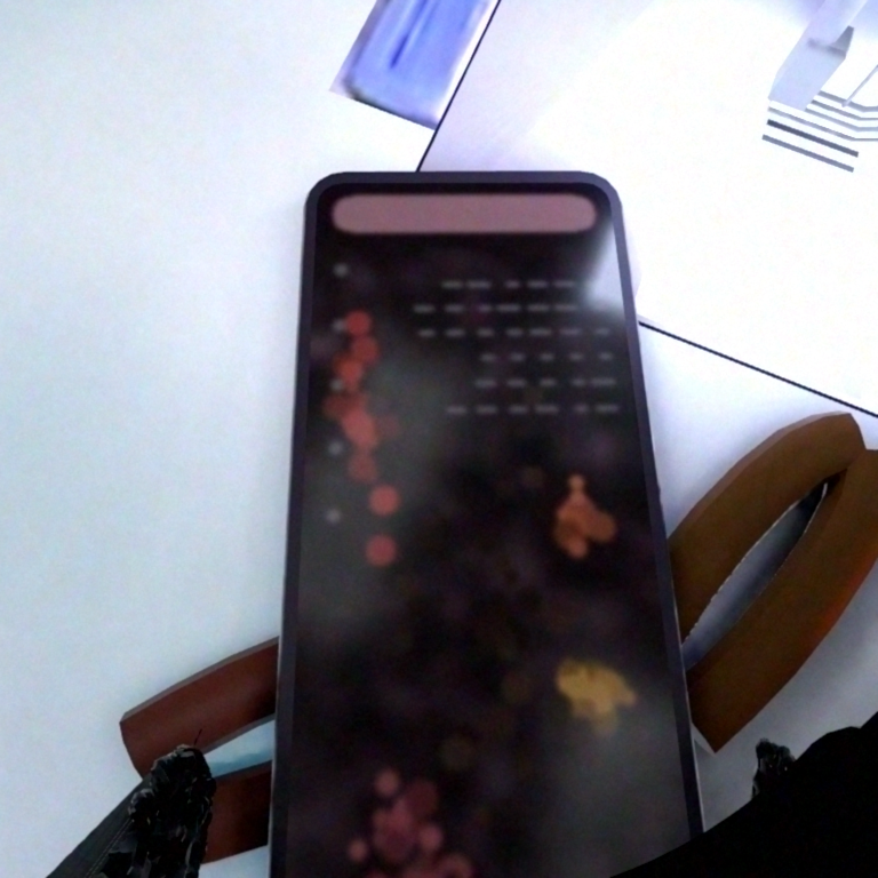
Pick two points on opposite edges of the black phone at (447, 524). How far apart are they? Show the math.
Actual size ≈ 7.5 cm
Edges: (285, 524), (665, 524)
Size in the image = 665 − 285 = 380 px
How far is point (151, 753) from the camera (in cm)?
12.1
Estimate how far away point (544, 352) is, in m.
0.138
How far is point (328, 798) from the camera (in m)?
0.110
